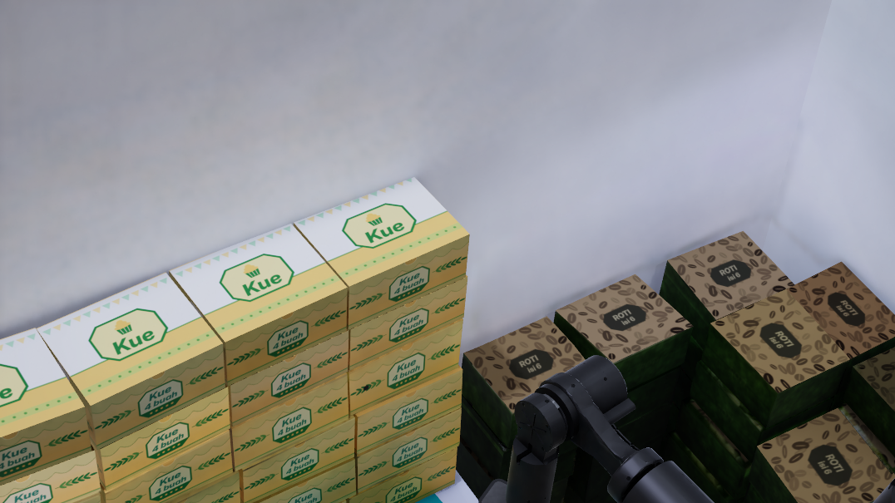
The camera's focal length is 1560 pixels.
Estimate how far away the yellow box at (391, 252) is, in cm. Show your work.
Real span ≈ 13.1 cm
Edge pixels: (366, 195), (413, 300)
Apparent span = sqrt((413 - 366)^2 + (300 - 195)^2) = 115 px
Distance from the camera = focal length * real span / apparent span = 1560 * 13.1 / 115 = 177.7 cm
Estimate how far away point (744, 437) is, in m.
2.107
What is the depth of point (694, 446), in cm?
220.3
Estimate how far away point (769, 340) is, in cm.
208.8
